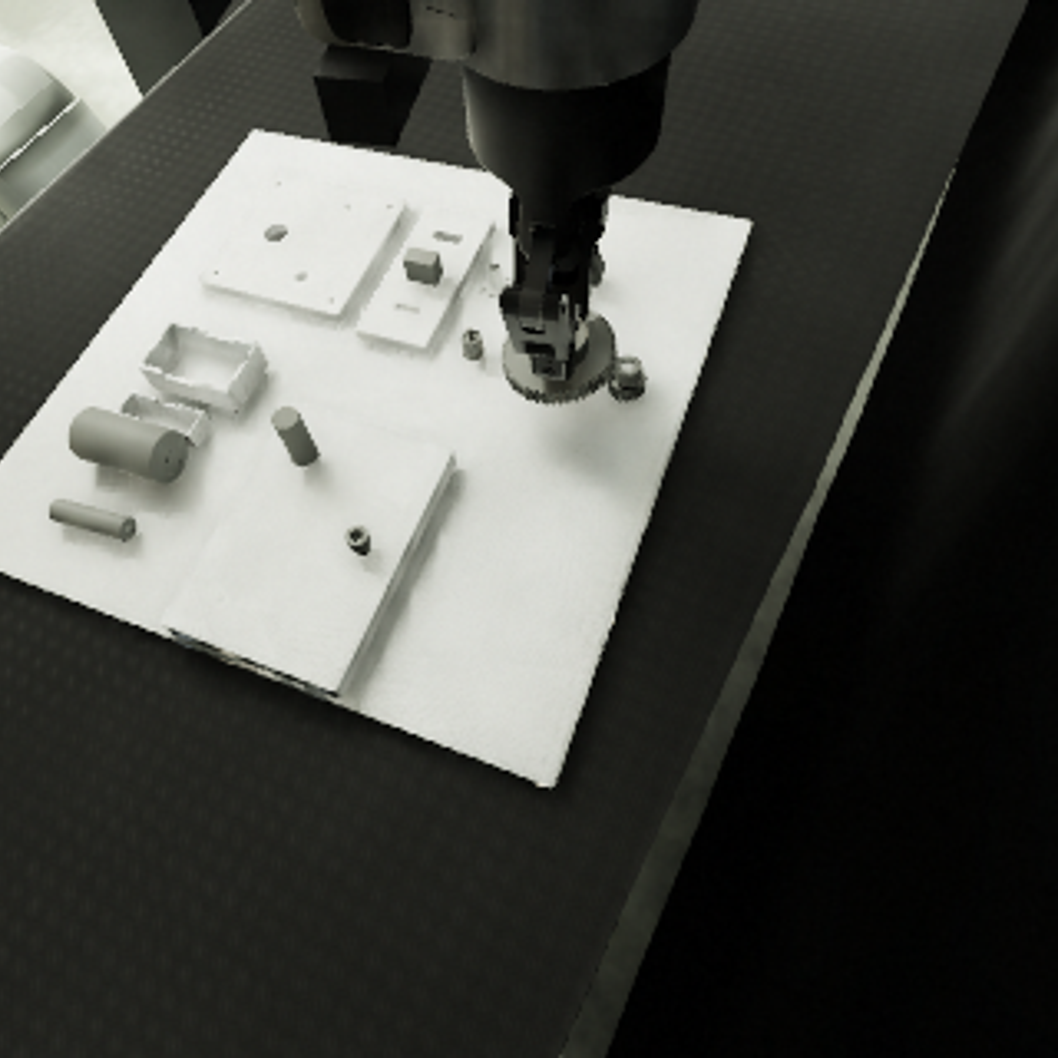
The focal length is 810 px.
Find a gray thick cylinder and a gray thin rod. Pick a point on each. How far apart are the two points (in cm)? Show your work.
Gray thick cylinder: at (87, 441), depth ≈ 46.4 cm
Gray thin rod: at (94, 514), depth ≈ 45.7 cm
Offset across the image ≈ 4.2 cm
Depth offset = 46.4 − 45.7 = 0.7 cm
Straight-line distance = √(offset across the image² + depth offset²) = √(4.2² + 0.7²) = 4.3 cm
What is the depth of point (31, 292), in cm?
58.0
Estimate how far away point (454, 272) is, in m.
0.524
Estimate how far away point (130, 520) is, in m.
0.458
